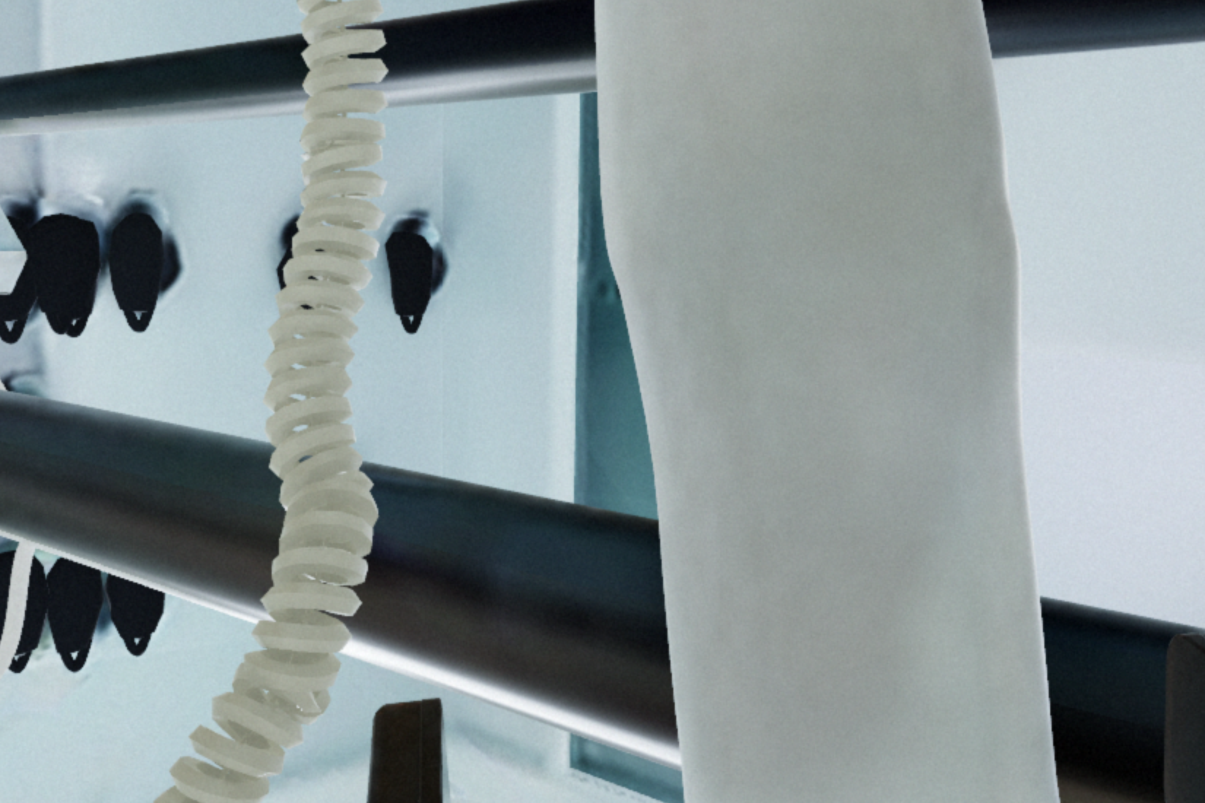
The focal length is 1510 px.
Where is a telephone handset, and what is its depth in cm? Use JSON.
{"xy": [901, 802], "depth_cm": 17.0}
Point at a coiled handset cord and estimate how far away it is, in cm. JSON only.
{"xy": [332, 488], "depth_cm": 21.3}
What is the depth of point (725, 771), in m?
0.171
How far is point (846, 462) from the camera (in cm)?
17.2
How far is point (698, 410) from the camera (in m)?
0.174
